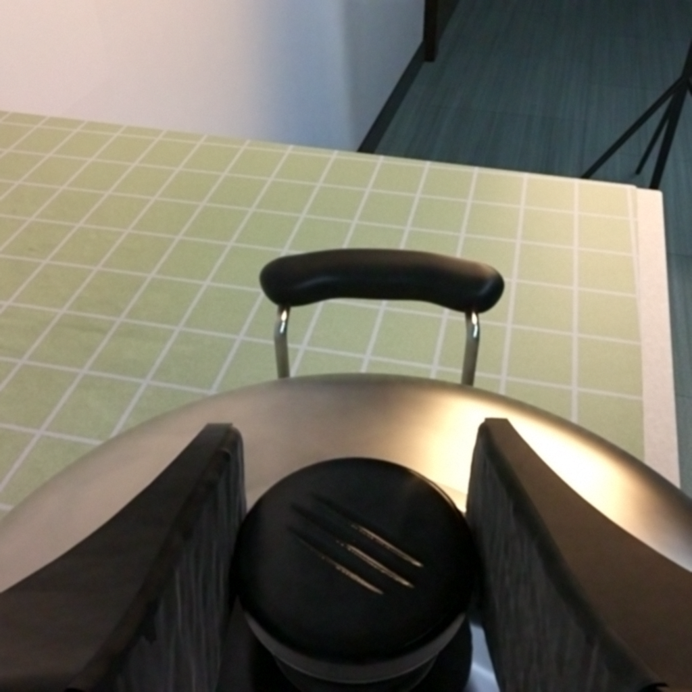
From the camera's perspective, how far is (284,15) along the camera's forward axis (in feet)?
4.55

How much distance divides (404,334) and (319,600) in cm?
35.8

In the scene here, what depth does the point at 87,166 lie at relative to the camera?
622 mm

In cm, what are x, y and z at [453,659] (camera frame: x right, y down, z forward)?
(1.8, 5.2, 12.4)

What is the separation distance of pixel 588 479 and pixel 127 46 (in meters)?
0.90

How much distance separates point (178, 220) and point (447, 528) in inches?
18.93

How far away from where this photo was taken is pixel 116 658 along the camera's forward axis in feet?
0.20

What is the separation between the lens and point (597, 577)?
7.6 cm

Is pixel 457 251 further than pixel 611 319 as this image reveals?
Yes

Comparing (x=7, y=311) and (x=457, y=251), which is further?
(x=457, y=251)

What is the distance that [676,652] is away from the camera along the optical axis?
6.1 cm

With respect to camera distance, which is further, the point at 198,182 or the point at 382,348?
the point at 198,182

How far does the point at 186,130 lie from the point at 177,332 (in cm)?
71.8

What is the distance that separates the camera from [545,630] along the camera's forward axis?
0.08 m

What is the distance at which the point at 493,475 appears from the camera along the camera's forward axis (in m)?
0.10

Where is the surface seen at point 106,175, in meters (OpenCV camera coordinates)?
(-0.194, -0.138, 0.611)

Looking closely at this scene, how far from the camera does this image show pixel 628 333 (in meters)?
0.46

